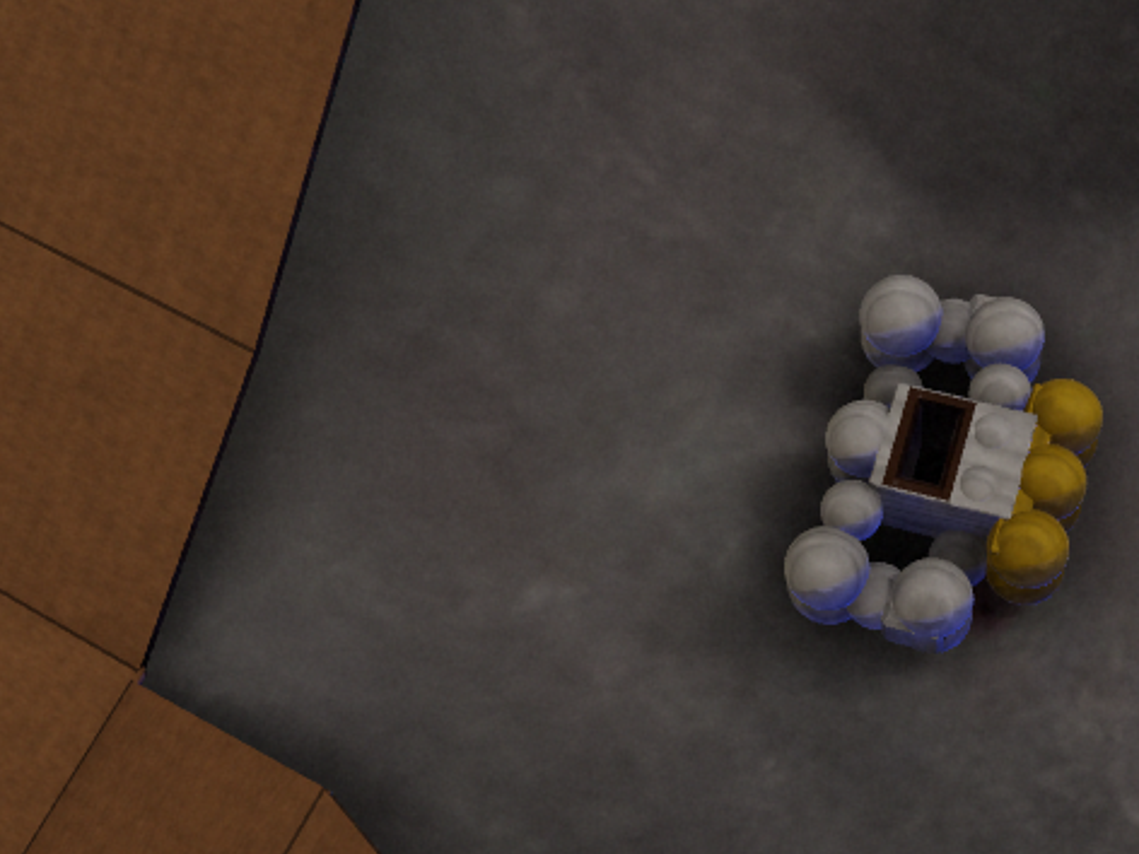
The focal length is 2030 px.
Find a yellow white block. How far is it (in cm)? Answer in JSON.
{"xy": [1012, 505], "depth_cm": 35.1}
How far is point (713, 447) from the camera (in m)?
0.390
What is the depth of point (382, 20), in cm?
43.6
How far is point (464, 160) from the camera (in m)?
0.421
